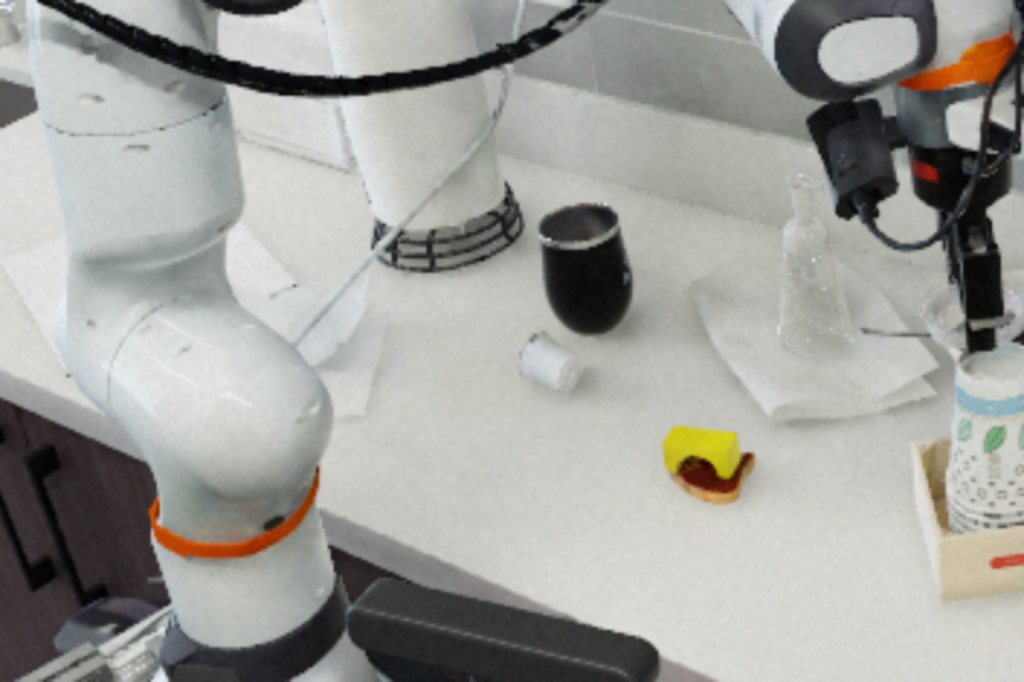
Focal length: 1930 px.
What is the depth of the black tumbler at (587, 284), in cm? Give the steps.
Real size ≈ 13.3 cm
Endpoints: (579, 203), (593, 335)
Apparent size = √((593 − 579)² + (335 − 203)²) = 133 px
Depth = focal length × real size / apparent size = 1930 × 13.3 / 133 = 193.0 cm
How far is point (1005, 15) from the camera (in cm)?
130.9
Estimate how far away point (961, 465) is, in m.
1.516
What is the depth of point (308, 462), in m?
1.217
